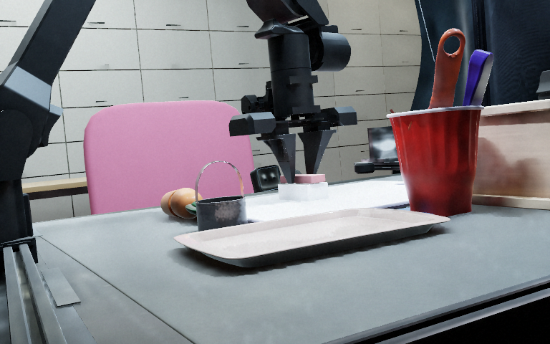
I need to know which is nearer the camera, the steel biscuit cutter at (210, 216) or the white speckled block at (321, 190). Reply in plain English.
Pretty sure it's the steel biscuit cutter.
So how long's the blue utensil at (481, 74)? Reply in plain English.
Around 2.1 in, longest side.
What is the direct line distance between the red utensil at (442, 75) and the steel biscuit cutter at (210, 216)? Reply in plain English.
Roughly 10.7 in.
